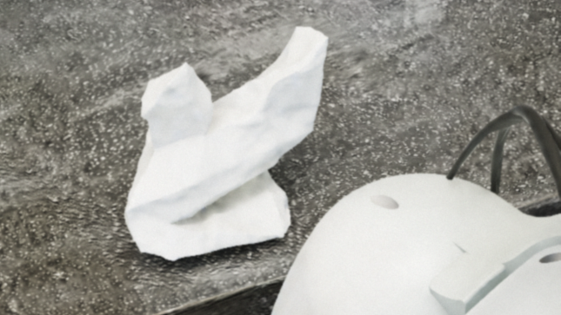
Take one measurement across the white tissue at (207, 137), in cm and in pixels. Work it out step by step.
True size ≈ 9.5 cm
Edges: (147, 129), (288, 150)
Apparent size = √((288 − 147)² + (150 − 129)²) = 143 px
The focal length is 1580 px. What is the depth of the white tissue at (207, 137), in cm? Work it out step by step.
Distance from the camera = focal length × true size / apparent size = 1580 × 9.5 / 143 = 105.0 cm
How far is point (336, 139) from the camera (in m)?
1.096
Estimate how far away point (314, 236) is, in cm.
57.5
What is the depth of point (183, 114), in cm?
97.8
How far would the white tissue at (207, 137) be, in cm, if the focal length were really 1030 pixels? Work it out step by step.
Distance from the camera = focal length × true size / apparent size = 1030 × 9.5 / 143 = 68.4 cm
